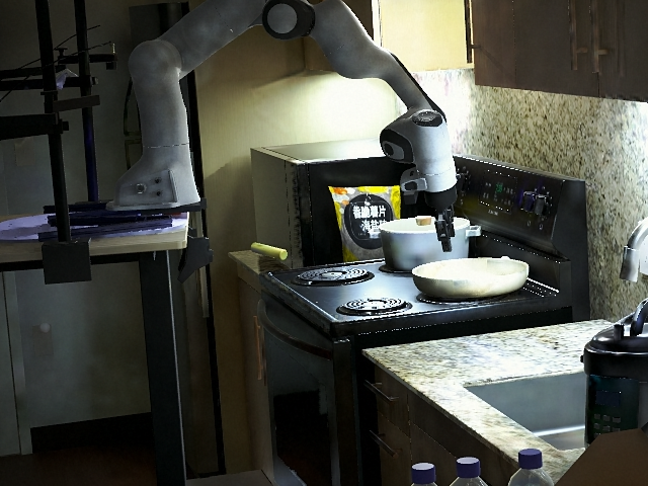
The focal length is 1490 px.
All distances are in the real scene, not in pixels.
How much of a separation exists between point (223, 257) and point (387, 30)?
1143mm

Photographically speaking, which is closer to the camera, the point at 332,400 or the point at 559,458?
the point at 559,458

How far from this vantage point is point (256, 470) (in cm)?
489.1

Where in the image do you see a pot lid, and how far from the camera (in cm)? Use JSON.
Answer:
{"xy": [421, 221], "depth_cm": 401.5}

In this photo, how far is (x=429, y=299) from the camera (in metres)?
3.719

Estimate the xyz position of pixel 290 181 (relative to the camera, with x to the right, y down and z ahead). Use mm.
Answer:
(-100, -180, 4374)

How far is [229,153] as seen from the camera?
4905 millimetres

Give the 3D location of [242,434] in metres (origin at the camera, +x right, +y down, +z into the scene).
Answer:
(-0.277, 0.651, 5.050)

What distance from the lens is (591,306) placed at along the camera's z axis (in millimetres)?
3649

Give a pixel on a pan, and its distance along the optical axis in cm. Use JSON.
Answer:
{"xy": [454, 273], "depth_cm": 380.6}

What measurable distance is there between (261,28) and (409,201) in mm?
1584

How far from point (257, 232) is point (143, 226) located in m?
1.549

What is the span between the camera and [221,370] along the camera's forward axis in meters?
4.999

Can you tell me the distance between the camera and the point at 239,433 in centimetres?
504.7

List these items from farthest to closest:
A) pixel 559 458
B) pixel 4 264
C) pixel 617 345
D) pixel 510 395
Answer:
1. pixel 4 264
2. pixel 510 395
3. pixel 559 458
4. pixel 617 345

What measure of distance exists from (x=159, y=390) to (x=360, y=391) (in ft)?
1.529

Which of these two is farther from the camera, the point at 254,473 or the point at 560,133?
the point at 254,473

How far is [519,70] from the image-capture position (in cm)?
315.4

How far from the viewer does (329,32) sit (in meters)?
3.405
